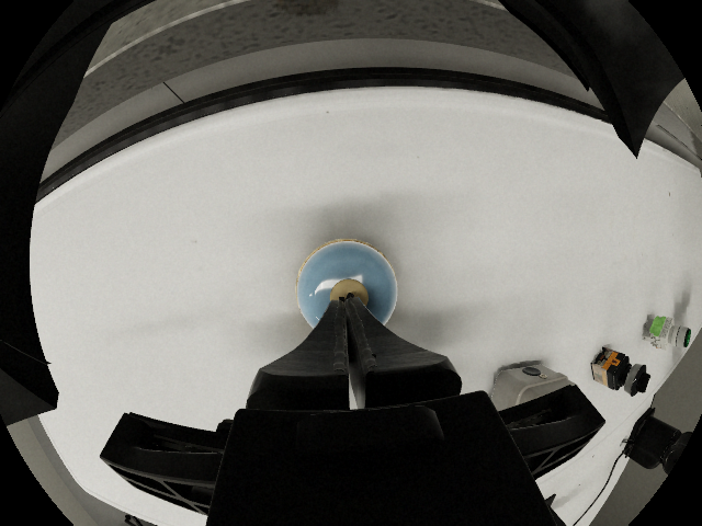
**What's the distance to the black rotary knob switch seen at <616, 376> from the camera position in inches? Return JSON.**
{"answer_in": 6}

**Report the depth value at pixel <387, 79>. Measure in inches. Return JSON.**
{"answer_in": 7}

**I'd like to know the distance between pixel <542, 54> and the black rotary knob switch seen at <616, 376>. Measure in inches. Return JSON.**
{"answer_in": 11}

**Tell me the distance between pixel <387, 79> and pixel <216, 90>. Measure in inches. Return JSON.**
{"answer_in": 5}

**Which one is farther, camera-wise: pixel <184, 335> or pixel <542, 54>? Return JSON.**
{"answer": "pixel <184, 335>"}

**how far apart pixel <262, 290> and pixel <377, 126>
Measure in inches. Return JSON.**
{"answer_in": 5}

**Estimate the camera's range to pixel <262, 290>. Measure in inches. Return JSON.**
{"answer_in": 6}

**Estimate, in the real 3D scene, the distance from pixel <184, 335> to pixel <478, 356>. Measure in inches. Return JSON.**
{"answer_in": 9}

